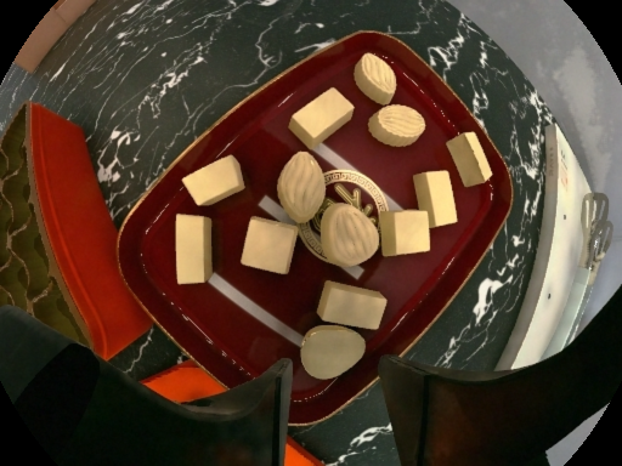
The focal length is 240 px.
The cream rounded chocolate at 340,353 is how far from the camera? I need it in mm. Leave out the unit.
119

Give the 3D distance separating the cream rectangular block at 326,118 and the red chocolate box at 69,187. I need it in mm. Leave out the unit.
159

Depth estimate for the cream oval confection at 305,177, please. I need it in mm. Leave out the unit.
116

